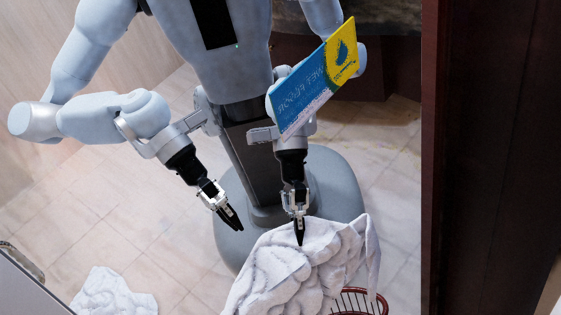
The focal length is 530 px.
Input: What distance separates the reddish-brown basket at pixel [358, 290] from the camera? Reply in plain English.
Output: Maybe 147 cm.
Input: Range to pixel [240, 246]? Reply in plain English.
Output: The depth is 181 cm.
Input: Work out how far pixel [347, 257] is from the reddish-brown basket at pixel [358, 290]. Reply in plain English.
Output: Best guess: 35 cm.
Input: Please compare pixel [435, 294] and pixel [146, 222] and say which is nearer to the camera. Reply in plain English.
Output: Pixel [435, 294] is nearer the lens.
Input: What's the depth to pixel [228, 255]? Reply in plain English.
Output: Looks like 182 cm.
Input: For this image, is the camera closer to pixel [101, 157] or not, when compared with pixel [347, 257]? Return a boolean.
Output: False
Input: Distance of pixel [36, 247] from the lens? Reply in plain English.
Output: Looks like 233 cm.
